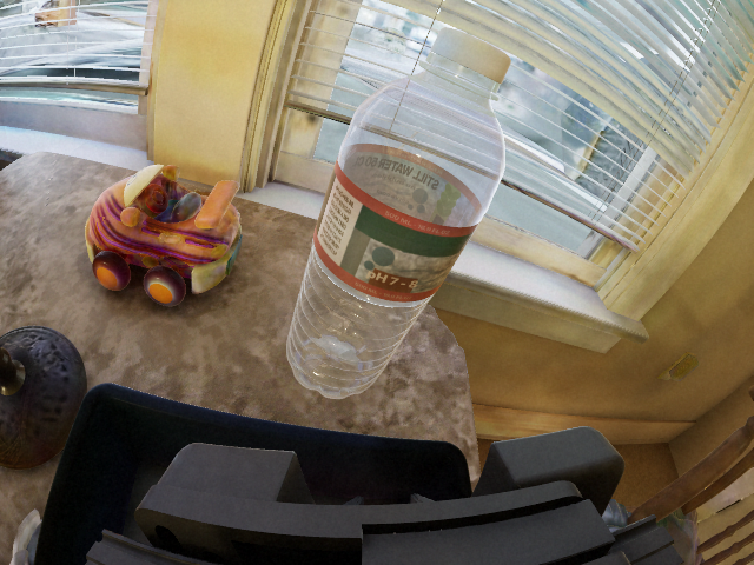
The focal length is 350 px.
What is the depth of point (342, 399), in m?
0.203
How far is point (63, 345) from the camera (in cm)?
14.4
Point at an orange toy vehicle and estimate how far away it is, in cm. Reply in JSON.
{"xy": [176, 239], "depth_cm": 18.4}
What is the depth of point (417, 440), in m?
0.143
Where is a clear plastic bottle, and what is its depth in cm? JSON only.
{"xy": [383, 207], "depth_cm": 11.2}
